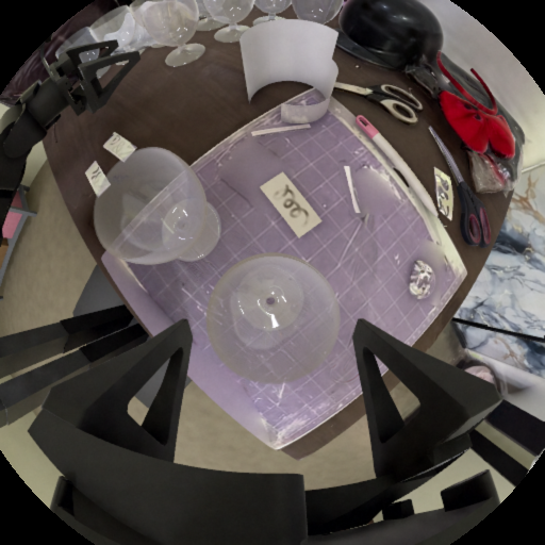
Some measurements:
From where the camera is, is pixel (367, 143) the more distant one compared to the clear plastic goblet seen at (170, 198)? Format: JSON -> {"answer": true}
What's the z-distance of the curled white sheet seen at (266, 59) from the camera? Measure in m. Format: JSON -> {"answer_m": 0.174}
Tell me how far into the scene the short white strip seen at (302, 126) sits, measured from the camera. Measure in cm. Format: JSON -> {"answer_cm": 21.8}
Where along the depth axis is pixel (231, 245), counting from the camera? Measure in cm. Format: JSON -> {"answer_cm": 21.9}
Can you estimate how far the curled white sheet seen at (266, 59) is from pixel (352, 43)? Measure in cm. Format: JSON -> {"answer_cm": 20.0}
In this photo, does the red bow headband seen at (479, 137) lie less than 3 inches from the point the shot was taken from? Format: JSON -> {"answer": false}
